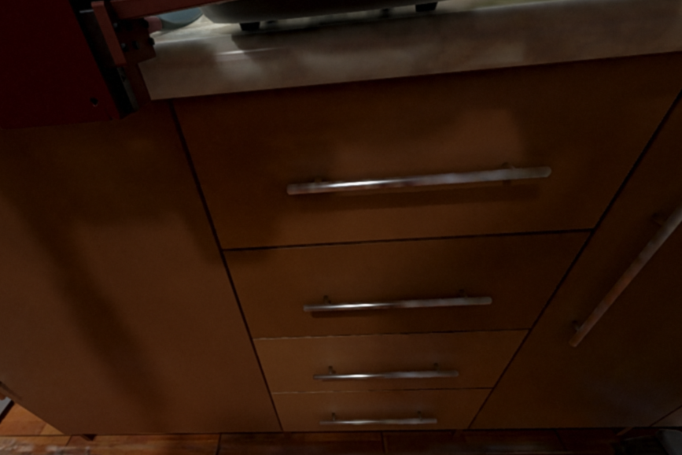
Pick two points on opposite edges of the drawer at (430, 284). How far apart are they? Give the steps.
Physical size ≈ 44.4 cm
Opposite edges: (238, 296), (561, 277)
Apparent size = √((561 − 238)² + (296 − 277)²) = 324 px
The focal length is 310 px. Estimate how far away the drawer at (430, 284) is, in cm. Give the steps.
Distance from the camera = focal length × physical size ÷ apparent size = 310 × 44.4 ÷ 324 = 42.5 cm
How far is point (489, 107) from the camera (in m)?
0.276
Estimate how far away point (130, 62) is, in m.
0.159
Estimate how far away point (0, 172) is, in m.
0.326
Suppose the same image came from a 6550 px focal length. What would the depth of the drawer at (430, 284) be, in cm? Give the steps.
Distance from the camera = focal length × physical size ÷ apparent size = 6550 × 44.4 ÷ 324 = 897.6 cm
